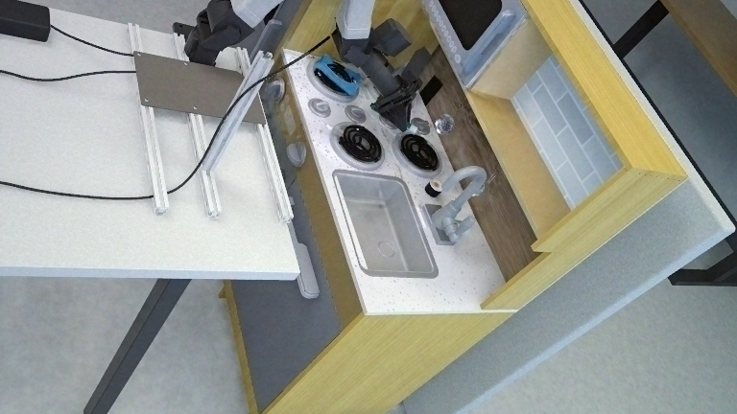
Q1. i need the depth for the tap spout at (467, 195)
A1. It's roughly 4.5 ft from the lens.

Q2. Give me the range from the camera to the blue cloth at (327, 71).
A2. Roughly 5.1 ft.

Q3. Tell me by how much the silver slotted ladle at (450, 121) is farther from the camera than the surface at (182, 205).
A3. 1.7 ft more distance.

